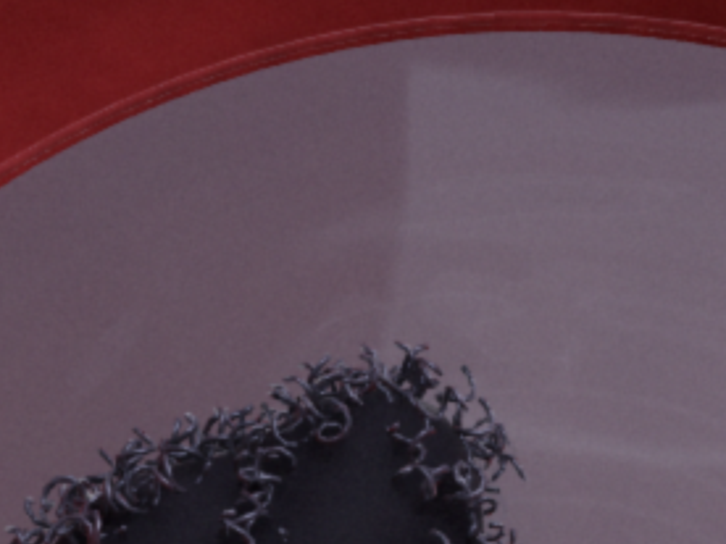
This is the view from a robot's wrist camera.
Q1. Judge whether pixel [595, 9] lies more than 600 millimetres away from the camera. Write 1 for yes and 0 for no.
A1. 0

Q2. What's the range from the camera to pixel [72, 19]? (in mm) Just the number.
A2. 242

Q3. Is pixel [459, 521] in front of pixel [180, 80], as seen from the camera? Write 1 for yes and 0 for no.
A3. 1

